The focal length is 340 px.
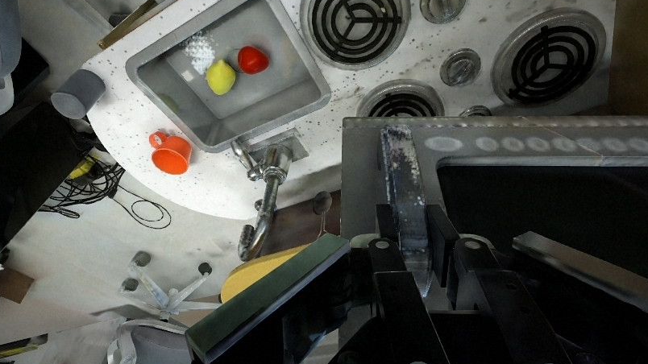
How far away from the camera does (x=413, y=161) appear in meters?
0.173

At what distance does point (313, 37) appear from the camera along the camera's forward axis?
1.469 feet

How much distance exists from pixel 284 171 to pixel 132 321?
1633 mm

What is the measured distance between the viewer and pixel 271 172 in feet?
1.727

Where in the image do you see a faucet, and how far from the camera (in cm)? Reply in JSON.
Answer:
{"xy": [246, 249], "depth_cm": 47.3}

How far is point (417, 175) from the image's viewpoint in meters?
0.166

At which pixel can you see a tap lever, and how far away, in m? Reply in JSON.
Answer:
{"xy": [235, 147], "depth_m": 0.553}

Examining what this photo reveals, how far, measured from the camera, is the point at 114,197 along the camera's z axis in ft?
5.173

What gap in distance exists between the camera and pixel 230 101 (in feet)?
1.990

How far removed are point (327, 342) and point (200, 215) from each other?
134.5 centimetres

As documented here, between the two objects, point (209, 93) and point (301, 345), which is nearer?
point (301, 345)

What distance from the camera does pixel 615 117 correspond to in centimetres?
24.6

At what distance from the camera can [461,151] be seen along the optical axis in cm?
22.7

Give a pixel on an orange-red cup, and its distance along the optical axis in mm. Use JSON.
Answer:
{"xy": [176, 163], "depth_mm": 600}

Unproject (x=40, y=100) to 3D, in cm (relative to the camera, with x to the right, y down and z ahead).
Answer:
(-98.0, -28.1, 122.0)

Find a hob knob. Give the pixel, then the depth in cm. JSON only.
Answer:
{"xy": [444, 5], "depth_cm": 40.0}

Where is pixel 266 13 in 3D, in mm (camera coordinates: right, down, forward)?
(-81, -239, 501)

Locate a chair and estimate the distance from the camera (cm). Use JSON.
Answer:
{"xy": [164, 351], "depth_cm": 174.2}

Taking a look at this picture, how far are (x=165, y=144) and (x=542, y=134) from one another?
51.7cm

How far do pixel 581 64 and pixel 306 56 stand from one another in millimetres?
355

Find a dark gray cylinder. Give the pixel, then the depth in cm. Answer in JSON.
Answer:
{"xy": [85, 84], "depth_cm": 48.6}

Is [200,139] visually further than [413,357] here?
Yes

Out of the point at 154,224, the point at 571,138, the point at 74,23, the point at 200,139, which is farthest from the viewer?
the point at 154,224
